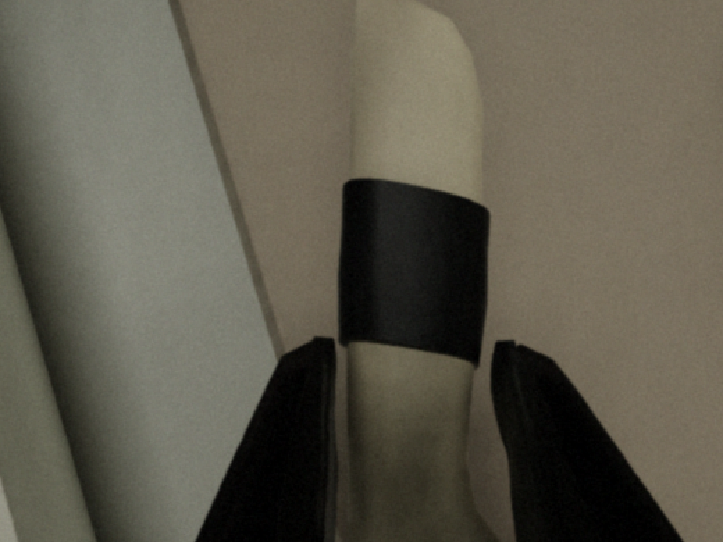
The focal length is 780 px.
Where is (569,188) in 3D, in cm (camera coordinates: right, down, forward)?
(5.3, -2.1, 19.9)

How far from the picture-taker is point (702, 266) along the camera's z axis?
204 millimetres

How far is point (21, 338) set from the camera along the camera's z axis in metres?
0.307

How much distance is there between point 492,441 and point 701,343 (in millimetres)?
62

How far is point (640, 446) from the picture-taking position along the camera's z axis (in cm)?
19.3

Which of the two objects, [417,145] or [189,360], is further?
[189,360]

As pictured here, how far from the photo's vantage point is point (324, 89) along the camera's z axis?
0.189 m

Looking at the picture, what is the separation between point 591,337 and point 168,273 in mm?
221

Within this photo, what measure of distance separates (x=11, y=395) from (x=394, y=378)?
195mm

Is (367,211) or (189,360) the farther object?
(189,360)

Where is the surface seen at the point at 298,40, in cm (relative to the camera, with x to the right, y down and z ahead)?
(-1.5, -5.5, 18.9)

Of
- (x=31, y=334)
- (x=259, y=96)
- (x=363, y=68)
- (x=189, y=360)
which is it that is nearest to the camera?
(x=363, y=68)

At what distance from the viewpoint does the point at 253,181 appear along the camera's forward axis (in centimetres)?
18.2

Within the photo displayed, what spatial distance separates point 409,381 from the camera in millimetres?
112

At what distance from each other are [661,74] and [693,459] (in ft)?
0.332

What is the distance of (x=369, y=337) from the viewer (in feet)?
0.365

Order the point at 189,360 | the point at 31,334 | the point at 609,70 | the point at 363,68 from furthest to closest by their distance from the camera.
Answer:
the point at 189,360, the point at 31,334, the point at 609,70, the point at 363,68

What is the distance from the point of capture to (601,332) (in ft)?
0.640

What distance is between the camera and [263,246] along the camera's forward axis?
180mm

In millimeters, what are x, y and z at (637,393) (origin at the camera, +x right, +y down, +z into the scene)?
(69, 31, 195)

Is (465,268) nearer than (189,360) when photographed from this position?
Yes

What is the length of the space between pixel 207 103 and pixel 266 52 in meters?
0.019
